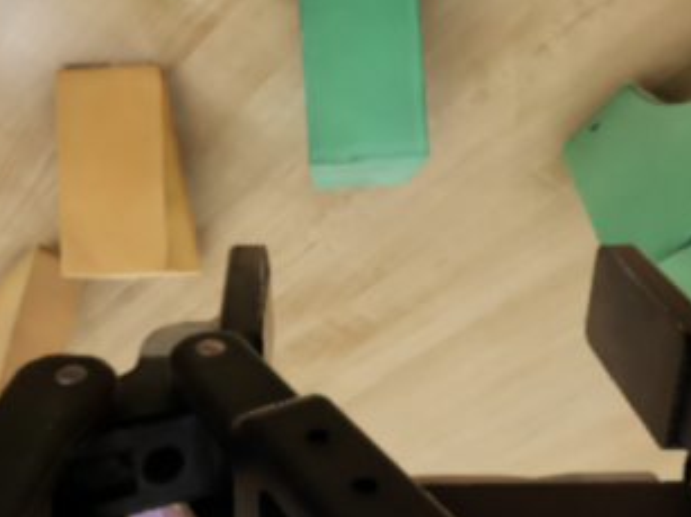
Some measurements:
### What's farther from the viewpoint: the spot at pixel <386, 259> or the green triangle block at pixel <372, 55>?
The spot at pixel <386, 259>

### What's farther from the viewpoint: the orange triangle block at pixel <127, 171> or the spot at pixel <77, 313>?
The spot at pixel <77, 313>

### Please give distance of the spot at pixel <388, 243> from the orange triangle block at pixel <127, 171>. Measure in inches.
Roughly 4.7 in

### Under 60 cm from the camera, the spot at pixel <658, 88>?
Yes

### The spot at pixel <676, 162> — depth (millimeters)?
Roughly 263 mm

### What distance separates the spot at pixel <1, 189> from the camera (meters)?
Roughly 0.313 m

